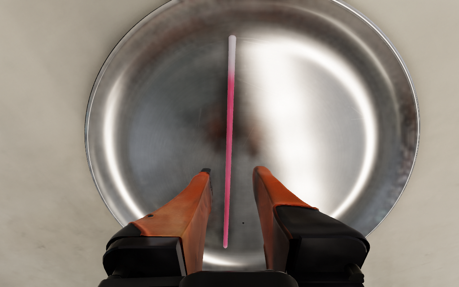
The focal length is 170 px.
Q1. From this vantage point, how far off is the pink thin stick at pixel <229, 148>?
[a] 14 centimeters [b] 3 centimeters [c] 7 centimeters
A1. [a]

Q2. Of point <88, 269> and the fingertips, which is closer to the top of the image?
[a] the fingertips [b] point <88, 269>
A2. [a]

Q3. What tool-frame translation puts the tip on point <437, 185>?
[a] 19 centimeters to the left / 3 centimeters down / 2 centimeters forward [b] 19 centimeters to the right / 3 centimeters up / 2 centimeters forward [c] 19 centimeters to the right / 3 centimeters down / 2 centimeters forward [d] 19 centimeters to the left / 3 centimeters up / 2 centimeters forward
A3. [c]

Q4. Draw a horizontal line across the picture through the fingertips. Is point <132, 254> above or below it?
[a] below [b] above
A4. [a]

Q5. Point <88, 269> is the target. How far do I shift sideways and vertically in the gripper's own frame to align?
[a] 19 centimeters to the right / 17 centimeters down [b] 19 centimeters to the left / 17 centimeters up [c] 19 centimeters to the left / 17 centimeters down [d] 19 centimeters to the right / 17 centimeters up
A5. [c]

